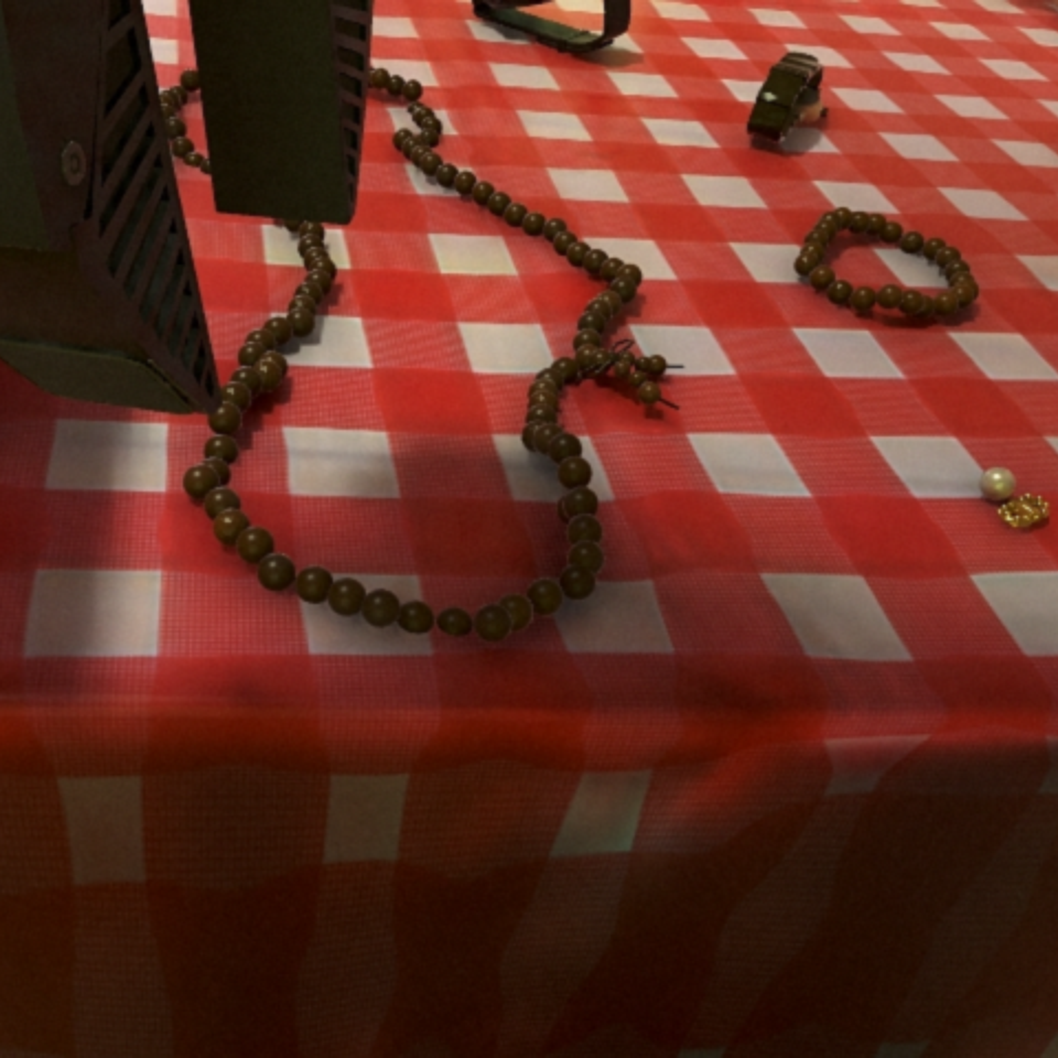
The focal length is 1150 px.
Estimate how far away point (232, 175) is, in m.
0.216
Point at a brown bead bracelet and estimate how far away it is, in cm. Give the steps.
Location: (816, 239)
Endpoints: (804, 244), (978, 292)
Size in the image = √((978 − 804)² + (292 − 244)²) = 180 px
Real size ≈ 5.5 cm
Depth = focal length × real size ÷ size in the image = 1150 × 5.5 ÷ 180 = 35.1 cm
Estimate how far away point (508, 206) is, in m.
0.377
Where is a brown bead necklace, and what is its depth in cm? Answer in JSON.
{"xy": [486, 618], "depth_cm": 22.9}
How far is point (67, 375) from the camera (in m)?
0.162
